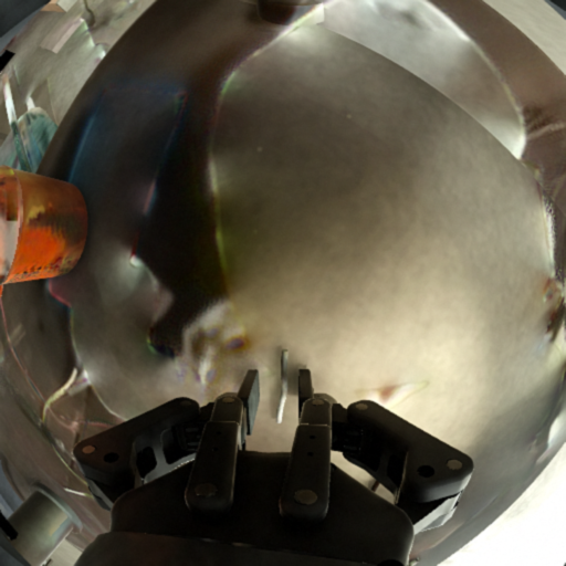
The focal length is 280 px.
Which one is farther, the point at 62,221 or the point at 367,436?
the point at 62,221

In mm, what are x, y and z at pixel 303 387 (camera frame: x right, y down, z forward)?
(10, 51, 131)

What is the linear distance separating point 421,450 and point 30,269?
207 mm

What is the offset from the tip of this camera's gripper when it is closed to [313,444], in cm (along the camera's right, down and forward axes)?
(1.2, -0.9, -8.0)

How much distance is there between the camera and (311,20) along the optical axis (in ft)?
0.397

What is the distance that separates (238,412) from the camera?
105mm

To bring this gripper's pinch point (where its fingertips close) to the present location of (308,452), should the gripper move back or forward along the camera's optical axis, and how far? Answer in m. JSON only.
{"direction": "back", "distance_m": 0.084}

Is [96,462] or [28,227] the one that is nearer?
[96,462]

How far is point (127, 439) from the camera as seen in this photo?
3.11 inches

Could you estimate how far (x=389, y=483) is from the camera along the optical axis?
8.3 centimetres

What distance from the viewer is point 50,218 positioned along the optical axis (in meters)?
0.121

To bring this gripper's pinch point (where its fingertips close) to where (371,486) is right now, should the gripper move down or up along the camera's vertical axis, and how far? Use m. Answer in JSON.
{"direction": "down", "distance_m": 0.091}

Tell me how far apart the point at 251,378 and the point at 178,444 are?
0.052 m

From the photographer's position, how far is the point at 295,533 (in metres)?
0.049

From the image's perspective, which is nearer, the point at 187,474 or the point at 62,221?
the point at 187,474

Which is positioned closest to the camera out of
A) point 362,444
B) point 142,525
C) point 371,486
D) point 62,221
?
point 142,525

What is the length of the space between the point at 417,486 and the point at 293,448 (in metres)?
0.040

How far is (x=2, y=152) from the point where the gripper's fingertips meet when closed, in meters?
0.645

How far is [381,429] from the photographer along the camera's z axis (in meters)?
0.089

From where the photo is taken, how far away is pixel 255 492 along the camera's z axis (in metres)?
0.064

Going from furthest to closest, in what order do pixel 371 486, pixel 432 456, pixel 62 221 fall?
pixel 371 486, pixel 62 221, pixel 432 456

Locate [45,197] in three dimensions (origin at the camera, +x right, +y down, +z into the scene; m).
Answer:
(-0.137, -0.049, 0.117)

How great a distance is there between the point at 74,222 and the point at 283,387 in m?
0.165

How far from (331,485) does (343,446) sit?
4.0 cm

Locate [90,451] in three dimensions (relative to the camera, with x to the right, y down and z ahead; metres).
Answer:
(-0.064, 0.056, 0.067)

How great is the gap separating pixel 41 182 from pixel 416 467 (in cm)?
22.1

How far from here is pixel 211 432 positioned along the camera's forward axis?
0.276 ft
